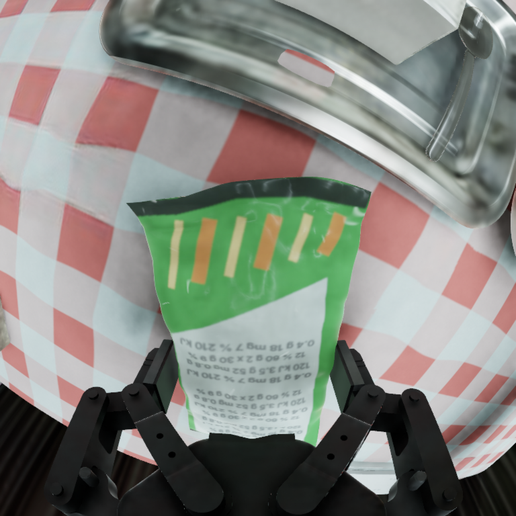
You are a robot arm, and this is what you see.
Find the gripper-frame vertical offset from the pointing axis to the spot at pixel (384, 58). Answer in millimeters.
Up by 162 millimeters.
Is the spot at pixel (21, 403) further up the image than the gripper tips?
Nope.
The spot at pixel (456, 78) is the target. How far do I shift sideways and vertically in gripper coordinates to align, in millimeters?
Right by 119 millimeters, up by 164 millimeters.
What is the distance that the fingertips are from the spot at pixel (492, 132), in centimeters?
About 20.1 centimeters.
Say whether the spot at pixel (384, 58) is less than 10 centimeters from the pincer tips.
Nope.
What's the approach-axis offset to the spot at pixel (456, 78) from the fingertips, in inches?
About 0.4 inches.
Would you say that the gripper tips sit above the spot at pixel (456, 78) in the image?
Nope.
